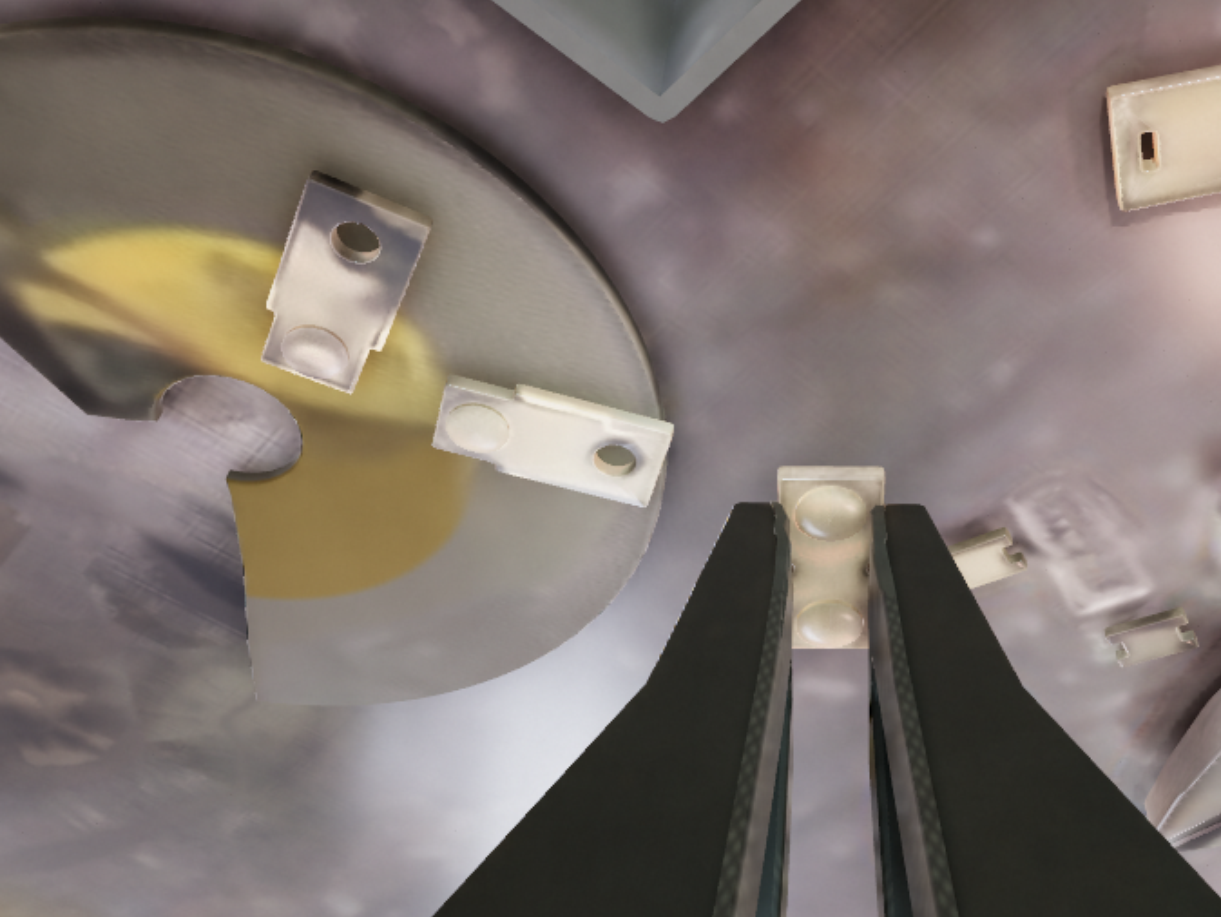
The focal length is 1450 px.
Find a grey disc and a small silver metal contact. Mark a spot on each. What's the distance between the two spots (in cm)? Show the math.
Grey disc: at (439, 575), depth ≈ 18.2 cm
Small silver metal contact: at (542, 419), depth ≈ 16.2 cm
Gap across the image ≈ 2.6 cm
Depth gap = 18.2 - 16.2 = 2.0 cm
Distance = √(gap across the image² + depth gap²) = √(2.6² + 2.0²) = 3.3 cm
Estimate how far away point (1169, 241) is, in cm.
15.1
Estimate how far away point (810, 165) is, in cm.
14.6
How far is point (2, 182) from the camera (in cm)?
14.6
